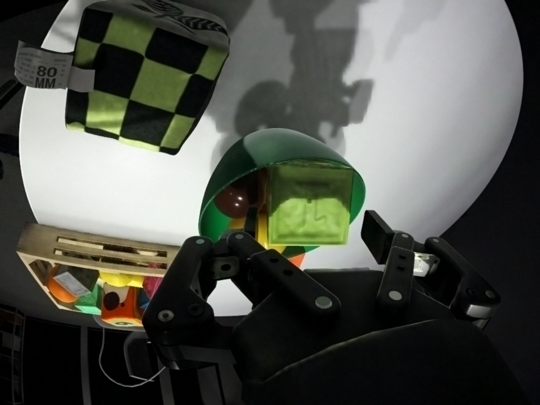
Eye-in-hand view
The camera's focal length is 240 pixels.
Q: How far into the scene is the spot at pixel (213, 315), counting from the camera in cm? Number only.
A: 7
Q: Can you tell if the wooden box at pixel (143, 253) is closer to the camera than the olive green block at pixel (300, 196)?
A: no
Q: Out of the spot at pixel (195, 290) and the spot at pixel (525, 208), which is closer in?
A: spot at pixel (195, 290)
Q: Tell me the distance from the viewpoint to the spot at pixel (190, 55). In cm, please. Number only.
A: 9
